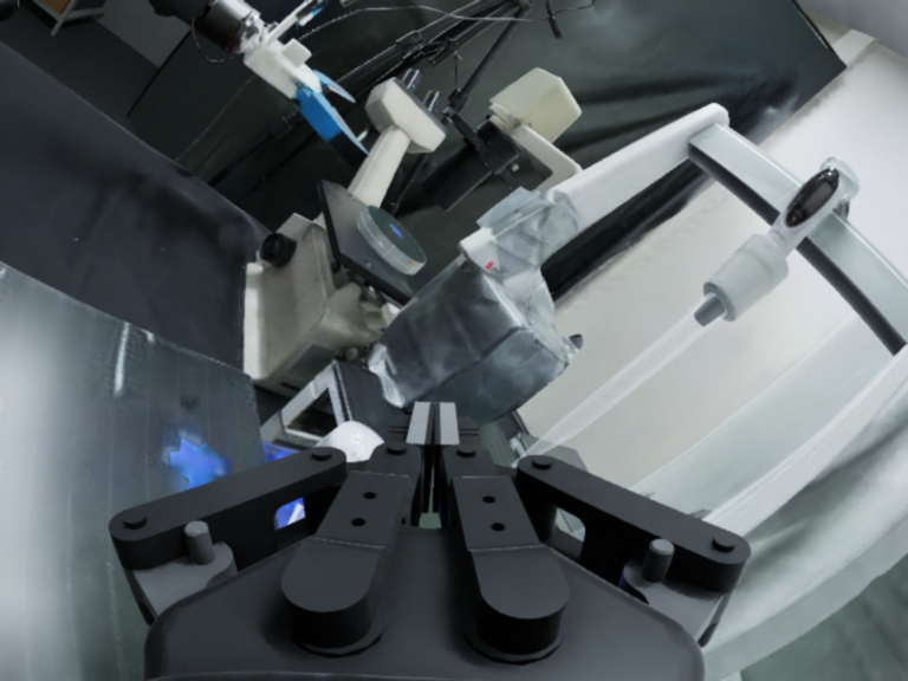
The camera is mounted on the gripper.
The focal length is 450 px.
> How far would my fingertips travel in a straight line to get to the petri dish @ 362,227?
35.6 centimeters
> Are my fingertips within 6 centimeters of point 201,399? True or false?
False
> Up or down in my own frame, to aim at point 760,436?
Down
